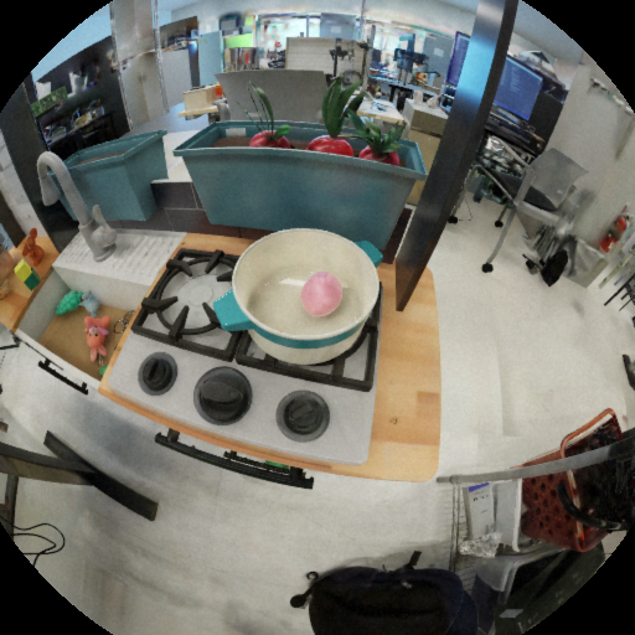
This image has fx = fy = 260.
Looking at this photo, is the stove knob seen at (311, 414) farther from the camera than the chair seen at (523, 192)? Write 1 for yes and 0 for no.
0
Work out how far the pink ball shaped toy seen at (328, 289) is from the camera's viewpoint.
8.9 inches
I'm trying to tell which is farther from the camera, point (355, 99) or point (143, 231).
Point (143, 231)
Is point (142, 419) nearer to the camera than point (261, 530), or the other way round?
Point (261, 530)
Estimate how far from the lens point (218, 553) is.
19.9 inches
